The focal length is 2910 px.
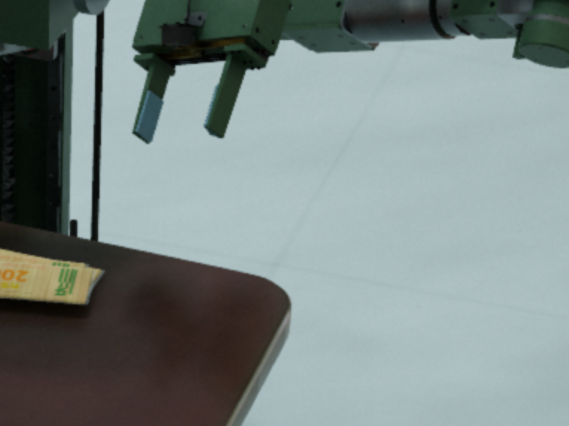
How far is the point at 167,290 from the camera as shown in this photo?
2.773 m

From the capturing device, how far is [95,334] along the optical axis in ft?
8.843

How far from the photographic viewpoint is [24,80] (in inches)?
141.03

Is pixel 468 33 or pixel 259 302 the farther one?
pixel 468 33

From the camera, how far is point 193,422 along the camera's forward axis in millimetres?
2576

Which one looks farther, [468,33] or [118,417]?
[468,33]

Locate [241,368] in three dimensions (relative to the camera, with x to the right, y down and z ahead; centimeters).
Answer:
(-3.9, 14.2, 265.7)

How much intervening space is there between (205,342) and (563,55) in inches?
19.31

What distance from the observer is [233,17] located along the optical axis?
281.6 cm

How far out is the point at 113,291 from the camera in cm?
276.5

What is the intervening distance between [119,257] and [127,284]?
0.051 meters

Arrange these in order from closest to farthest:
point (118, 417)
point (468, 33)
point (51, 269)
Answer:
point (118, 417) → point (51, 269) → point (468, 33)

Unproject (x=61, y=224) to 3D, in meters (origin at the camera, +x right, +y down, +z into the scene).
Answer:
(-0.278, 0.015, 3.636)

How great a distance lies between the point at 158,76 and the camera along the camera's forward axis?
9.424 ft

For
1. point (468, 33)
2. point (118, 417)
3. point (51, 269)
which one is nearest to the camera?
point (118, 417)

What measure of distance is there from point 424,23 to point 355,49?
136 millimetres

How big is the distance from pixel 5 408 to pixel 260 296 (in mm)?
312

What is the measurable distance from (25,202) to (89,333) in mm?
986

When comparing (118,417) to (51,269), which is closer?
(118,417)

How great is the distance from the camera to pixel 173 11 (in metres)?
2.875

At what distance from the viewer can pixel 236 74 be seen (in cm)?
281.2

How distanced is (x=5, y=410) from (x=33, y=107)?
106.7 cm

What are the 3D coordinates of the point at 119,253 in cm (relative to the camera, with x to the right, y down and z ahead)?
(-16.0, 3.9, 283.0)
